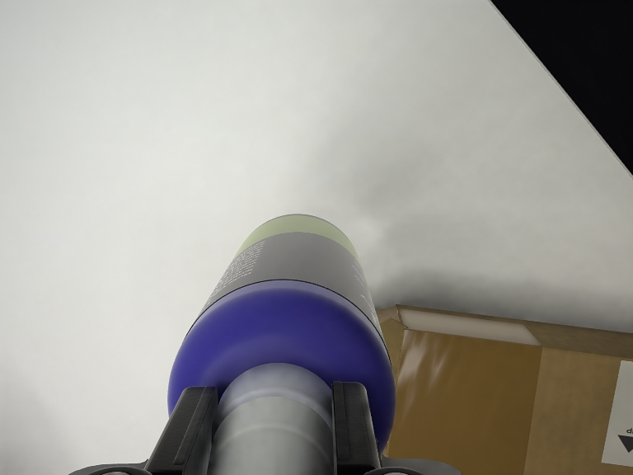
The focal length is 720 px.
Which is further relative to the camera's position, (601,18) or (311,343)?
(601,18)

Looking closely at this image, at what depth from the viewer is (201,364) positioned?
0.14 meters

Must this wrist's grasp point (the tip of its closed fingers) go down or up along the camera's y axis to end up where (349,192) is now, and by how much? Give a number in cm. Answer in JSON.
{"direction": "up", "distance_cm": 6.1}

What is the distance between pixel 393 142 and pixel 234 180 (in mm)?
82

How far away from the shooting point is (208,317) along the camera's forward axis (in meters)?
0.15

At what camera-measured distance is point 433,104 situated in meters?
0.36

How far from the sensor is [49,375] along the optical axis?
387mm

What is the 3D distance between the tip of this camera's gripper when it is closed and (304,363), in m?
0.01

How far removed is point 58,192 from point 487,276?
224 millimetres

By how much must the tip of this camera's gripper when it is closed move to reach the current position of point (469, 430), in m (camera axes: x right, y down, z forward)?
(0.077, 0.049, 0.188)

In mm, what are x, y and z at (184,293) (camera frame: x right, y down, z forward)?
(-69, 29, 377)

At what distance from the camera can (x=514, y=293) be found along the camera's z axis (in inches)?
14.59

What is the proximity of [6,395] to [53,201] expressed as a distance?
4.31 inches

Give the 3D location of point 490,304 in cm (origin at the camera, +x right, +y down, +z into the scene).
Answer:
(9.0, 3.4, 37.2)

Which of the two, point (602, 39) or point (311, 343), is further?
point (602, 39)

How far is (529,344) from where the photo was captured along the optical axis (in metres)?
0.32

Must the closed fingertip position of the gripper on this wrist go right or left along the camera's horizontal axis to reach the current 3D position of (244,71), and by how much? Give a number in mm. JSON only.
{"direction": "left", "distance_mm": 28}

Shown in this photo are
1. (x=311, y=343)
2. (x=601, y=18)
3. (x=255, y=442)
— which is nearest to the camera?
(x=255, y=442)

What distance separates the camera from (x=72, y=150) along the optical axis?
1.204ft

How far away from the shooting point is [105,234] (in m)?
0.37

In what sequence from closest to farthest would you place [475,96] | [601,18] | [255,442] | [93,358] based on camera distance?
[255,442] < [475,96] < [93,358] < [601,18]

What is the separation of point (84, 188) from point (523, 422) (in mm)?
242

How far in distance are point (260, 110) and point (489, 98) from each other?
0.11 metres

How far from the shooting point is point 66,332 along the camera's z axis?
383mm

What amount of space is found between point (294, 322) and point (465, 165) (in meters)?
0.24

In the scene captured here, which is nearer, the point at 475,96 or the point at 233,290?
the point at 233,290

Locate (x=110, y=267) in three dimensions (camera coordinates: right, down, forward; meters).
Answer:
(-0.107, 0.016, 0.376)
